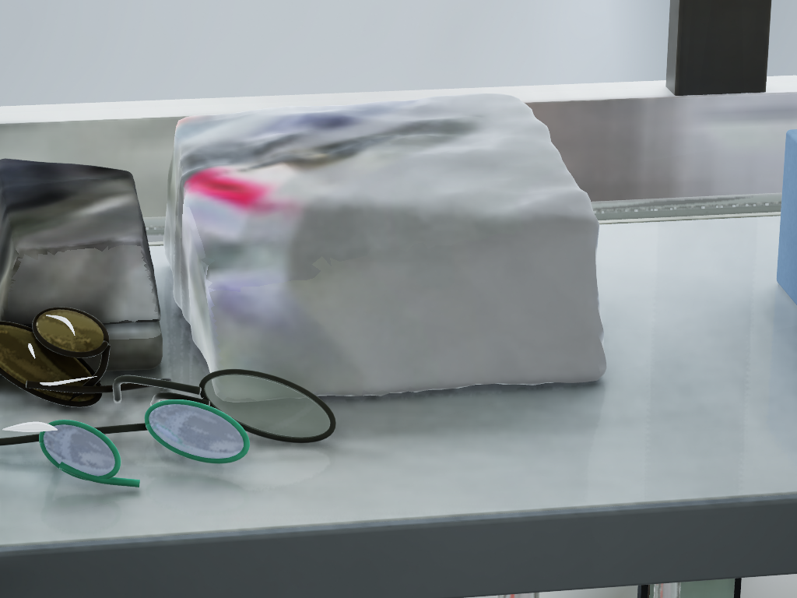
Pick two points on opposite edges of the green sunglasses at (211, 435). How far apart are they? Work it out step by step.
Physical size ≈ 6.8 cm
Edge pixels: (145, 414), (249, 448)
Apparent size = sqrt((249 - 145)^2 + (448 - 414)^2) = 109 px
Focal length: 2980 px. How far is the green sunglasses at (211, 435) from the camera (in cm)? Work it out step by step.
Depth = focal length * physical size / apparent size = 2980 * 6.8 / 109 = 185.9 cm
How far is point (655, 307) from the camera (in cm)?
204.0
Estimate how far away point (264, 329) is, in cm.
185.6
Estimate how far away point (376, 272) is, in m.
1.87
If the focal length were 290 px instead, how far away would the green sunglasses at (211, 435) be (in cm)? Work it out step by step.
Depth = focal length * physical size / apparent size = 290 * 6.8 / 109 = 18.1 cm
